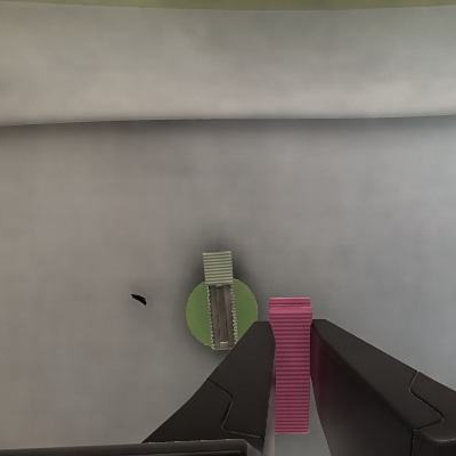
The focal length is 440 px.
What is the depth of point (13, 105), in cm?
14.0
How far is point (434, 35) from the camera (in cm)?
8.7
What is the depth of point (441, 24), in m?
0.082
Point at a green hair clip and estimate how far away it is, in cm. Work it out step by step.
Pixel: (216, 317)
Edge pixels: (221, 250), (221, 349)
Apparent size = 349 - 250 = 99 px
Actual size ~ 3.4 cm
Depth = focal length * actual size / apparent size = 440 * 3.4 / 99 = 15.1 cm
